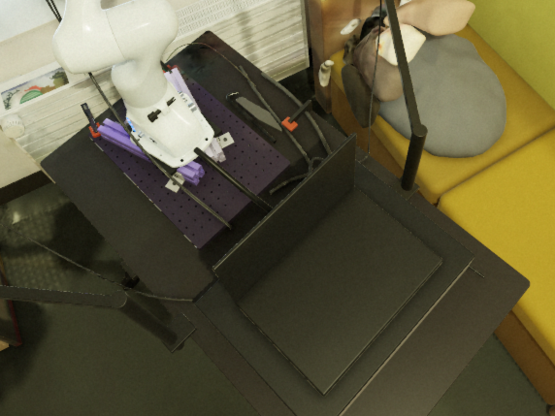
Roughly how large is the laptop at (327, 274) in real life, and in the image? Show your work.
Physical size ≈ 35.8 cm
Endpoints: (264, 335), (390, 215)
Apparent size = sqrt((390 - 264)^2 + (335 - 215)^2) = 174 px
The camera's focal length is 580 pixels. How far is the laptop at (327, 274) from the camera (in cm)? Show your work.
Depth = focal length * physical size / apparent size = 580 * 35.8 / 174 = 119.3 cm
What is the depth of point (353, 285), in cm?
116.7
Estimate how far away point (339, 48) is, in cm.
201.6
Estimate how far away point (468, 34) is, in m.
1.983
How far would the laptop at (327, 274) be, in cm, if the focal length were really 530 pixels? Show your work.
Depth = focal length * physical size / apparent size = 530 * 35.8 / 174 = 109.0 cm
